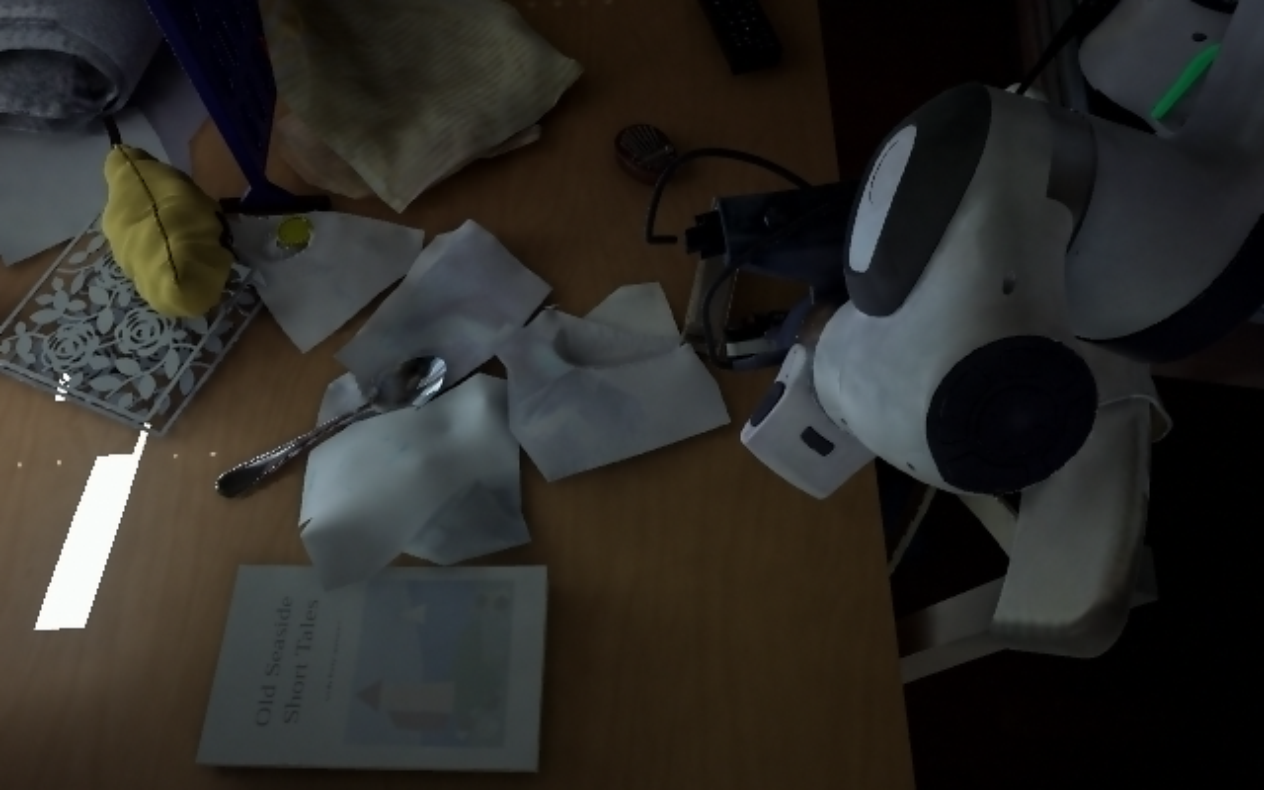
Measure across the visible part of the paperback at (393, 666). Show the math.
Actual span: about 21.9 cm
Endpoints: (217, 663), (544, 669)
Span in the image = sqrt((544 - 217)^2 + (669 - 663)^2) = 327 px
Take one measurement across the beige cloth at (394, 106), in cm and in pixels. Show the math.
Actual span: about 24.0 cm
Endpoints: (290, 106), (552, 106)
Span in the image = 552 - 290 = 262 px
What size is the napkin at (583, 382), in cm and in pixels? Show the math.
Actual span: about 15.7 cm
Endpoints: (509, 408), (690, 347)
Span in the image = sqrt((690 - 509)^2 + (408 - 347)^2) = 191 px
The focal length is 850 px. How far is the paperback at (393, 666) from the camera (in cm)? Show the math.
Depth = focal length * actual span / span in the image = 850 * 21.9 / 327 = 56.9 cm
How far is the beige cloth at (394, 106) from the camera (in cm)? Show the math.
Depth = focal length * actual span / span in the image = 850 * 24.0 / 262 = 77.9 cm
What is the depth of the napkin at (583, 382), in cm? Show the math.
Depth = focal length * actual span / span in the image = 850 * 15.7 / 191 = 69.9 cm
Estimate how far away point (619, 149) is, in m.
0.800
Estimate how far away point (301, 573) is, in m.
0.592
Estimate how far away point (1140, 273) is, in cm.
36.2
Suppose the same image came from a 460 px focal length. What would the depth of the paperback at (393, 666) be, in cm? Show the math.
Depth = focal length * actual span / span in the image = 460 * 21.9 / 327 = 30.8 cm
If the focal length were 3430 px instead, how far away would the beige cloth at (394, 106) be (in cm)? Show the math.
Depth = focal length * actual span / span in the image = 3430 * 24.0 / 262 = 314.2 cm
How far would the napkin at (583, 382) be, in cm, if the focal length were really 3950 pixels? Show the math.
Depth = focal length * actual span / span in the image = 3950 * 15.7 / 191 = 324.7 cm
